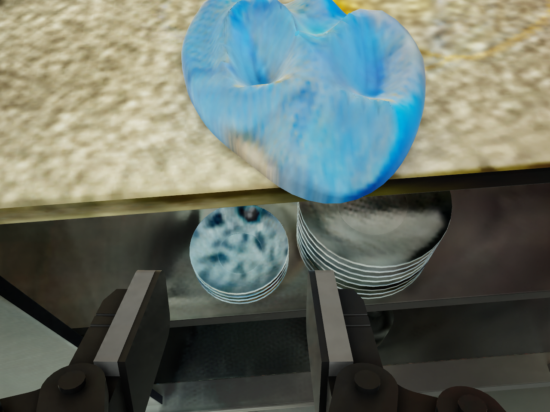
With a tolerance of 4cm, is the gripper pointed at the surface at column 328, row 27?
No

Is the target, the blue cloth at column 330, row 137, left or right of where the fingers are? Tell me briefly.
The blue cloth? right.

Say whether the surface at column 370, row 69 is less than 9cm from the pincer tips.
No

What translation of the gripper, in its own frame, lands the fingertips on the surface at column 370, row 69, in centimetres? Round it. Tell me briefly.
Shift 6cm right, 4cm up and 13cm forward.

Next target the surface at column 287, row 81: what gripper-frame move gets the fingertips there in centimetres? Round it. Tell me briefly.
Should be 2cm right, 4cm up and 10cm forward.

